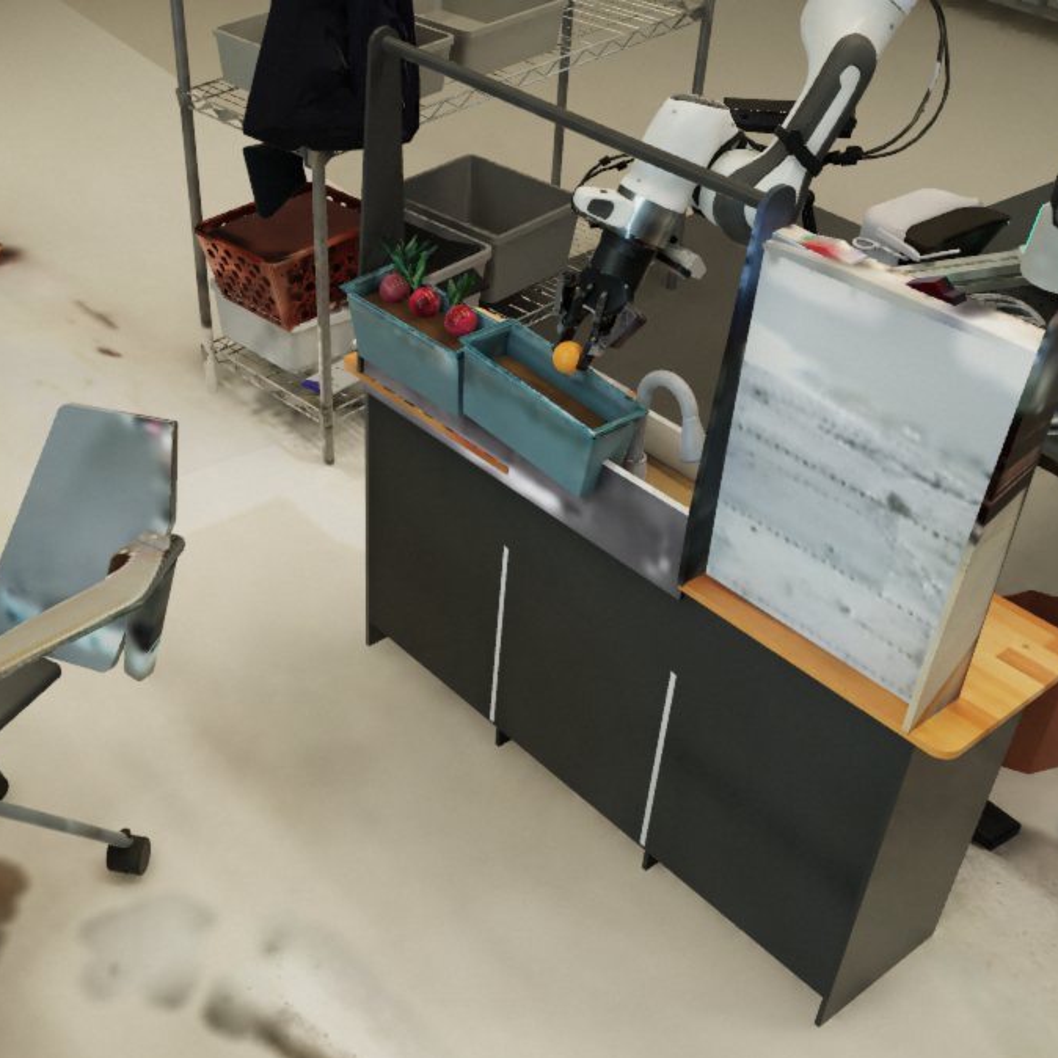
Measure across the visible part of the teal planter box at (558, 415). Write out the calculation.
Real size ≈ 26.2 cm
Opposite edges: (464, 351), (623, 459)
Size in pixels = √((623 − 464)² + (459 − 351)²) = 192 px
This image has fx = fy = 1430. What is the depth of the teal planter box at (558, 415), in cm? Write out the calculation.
Depth = focal length × real size / size in pixels = 1430 × 26.2 / 192 = 195.1 cm
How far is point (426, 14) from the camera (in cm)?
318.0
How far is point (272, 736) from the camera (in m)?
2.440
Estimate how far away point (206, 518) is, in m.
2.931
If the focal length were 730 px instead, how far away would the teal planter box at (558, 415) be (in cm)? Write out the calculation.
Depth = focal length × real size / size in pixels = 730 × 26.2 / 192 = 99.6 cm
